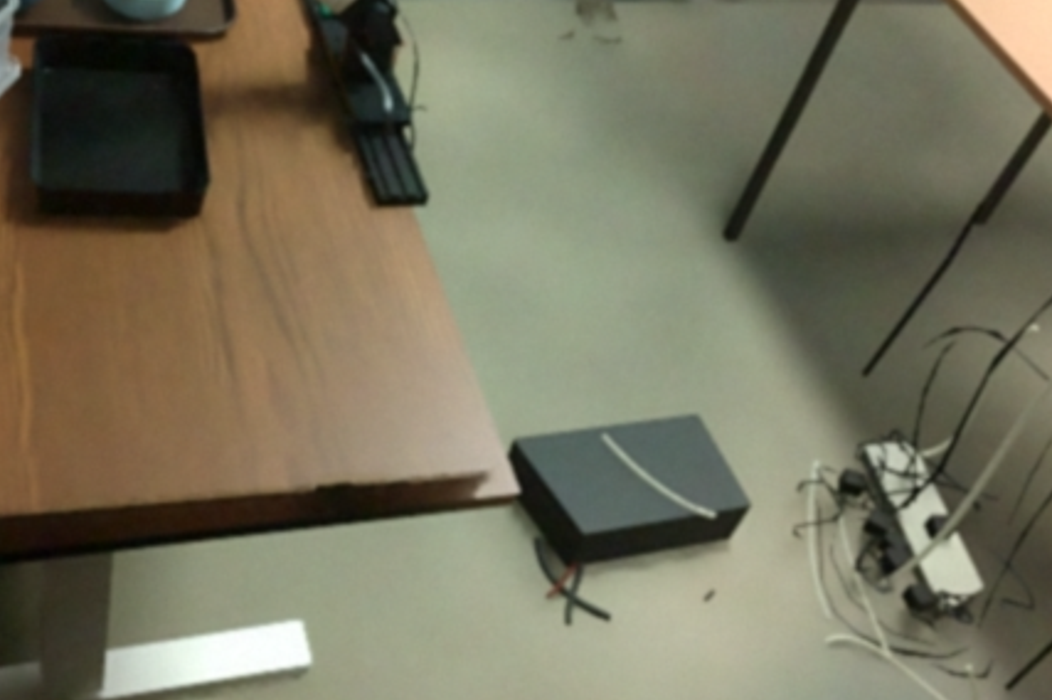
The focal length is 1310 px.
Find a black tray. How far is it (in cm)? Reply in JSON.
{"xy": [139, 156], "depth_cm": 146.0}
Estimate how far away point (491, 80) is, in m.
3.028
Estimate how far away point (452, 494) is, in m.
1.227
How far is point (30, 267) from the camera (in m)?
1.315
